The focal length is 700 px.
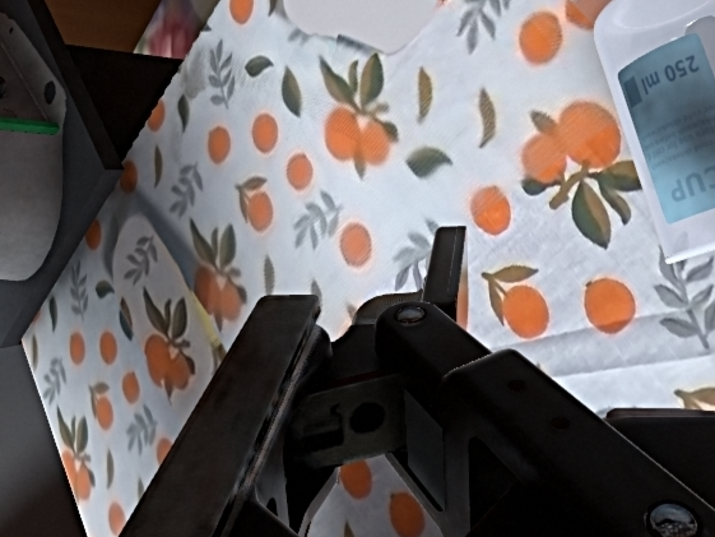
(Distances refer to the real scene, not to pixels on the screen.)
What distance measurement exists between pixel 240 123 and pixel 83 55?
10.14 inches

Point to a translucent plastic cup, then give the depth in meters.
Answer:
(707, 180), 0.172 meters

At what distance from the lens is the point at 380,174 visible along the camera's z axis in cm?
33.4

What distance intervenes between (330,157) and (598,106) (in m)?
0.149

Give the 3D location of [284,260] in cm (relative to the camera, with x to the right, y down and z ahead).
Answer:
(-3.4, -0.8, 38.9)

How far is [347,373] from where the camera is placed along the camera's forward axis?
0.118m

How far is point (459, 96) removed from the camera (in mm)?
295

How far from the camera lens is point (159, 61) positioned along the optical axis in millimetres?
641

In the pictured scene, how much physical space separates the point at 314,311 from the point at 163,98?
37.4 centimetres

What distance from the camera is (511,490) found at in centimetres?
8.9

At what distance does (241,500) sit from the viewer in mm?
89

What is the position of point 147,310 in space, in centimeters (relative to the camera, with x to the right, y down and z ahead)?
(-12.3, 2.0, 48.6)

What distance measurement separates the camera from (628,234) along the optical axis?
0.811 ft

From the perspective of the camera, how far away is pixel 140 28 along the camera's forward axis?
1044 mm
